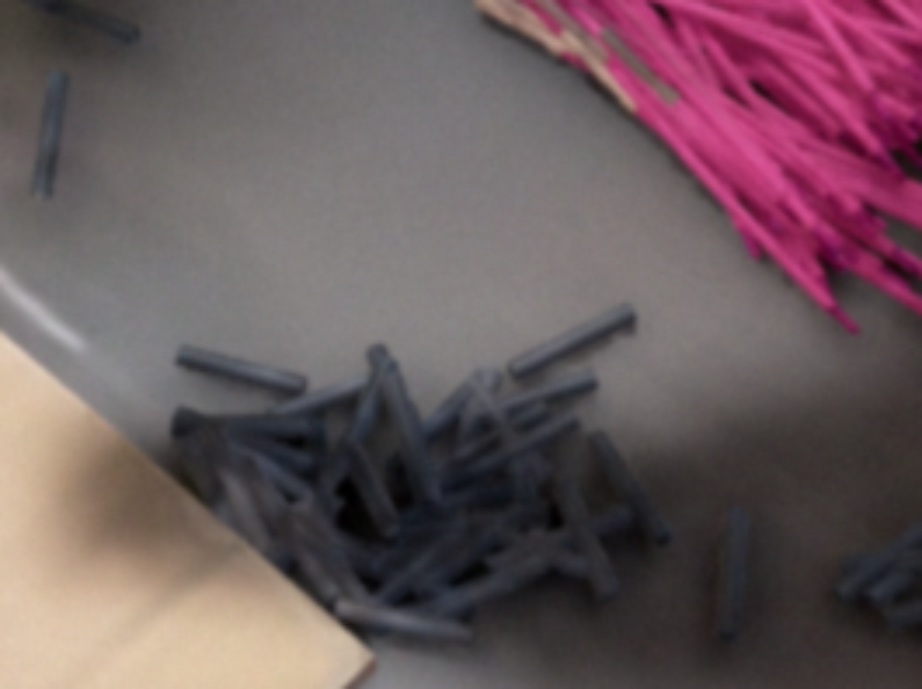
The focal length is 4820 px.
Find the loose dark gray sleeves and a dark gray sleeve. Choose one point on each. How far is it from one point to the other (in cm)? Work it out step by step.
Loose dark gray sleeves: at (241, 447), depth ≈ 68.6 cm
Dark gray sleeve: at (561, 349), depth ≈ 69.7 cm
Gap in the image plane ≈ 4.7 cm
Depth gap = 69.7 - 68.6 = 1.1 cm
Straight-line distance = sqrt(gap in the image plane^2 + depth gap^2) = sqrt(4.7^2 + 1.1^2) = 4.8 cm
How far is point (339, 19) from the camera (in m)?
0.736
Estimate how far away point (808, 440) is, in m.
0.691
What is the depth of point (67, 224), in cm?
71.5
